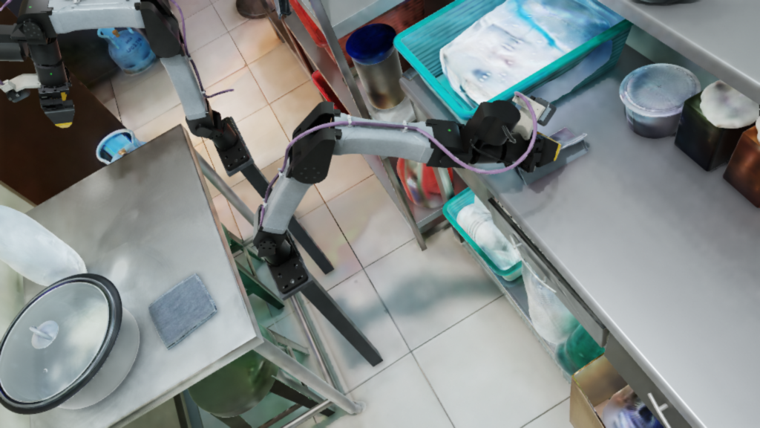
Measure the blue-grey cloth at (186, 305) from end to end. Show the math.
Physical size: about 14.4 cm
Edge pixels: (155, 329), (207, 291)
Size in pixels = sqrt((207 - 155)^2 + (329 - 291)^2) = 64 px
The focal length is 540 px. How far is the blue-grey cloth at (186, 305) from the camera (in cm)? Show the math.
Depth = focal length * physical size / size in pixels = 540 * 14.4 / 64 = 121.5 cm
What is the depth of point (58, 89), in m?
1.22
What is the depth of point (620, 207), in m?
1.03
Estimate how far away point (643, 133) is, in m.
1.09
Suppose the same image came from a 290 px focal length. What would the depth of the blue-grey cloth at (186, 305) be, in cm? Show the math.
Depth = focal length * physical size / size in pixels = 290 * 14.4 / 64 = 65.2 cm
